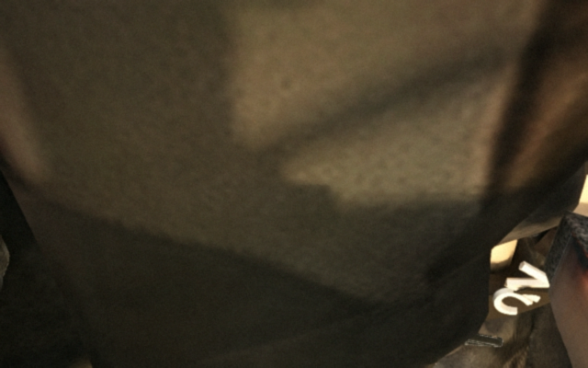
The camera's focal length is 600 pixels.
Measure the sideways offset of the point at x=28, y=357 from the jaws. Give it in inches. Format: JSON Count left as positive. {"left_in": 3.3}
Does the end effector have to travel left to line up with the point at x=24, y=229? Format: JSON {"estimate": true}
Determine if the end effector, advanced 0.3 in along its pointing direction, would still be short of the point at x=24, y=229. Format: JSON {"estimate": true}
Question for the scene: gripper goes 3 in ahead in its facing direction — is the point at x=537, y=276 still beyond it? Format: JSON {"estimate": true}
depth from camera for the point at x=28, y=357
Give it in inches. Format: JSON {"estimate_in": 7.7}
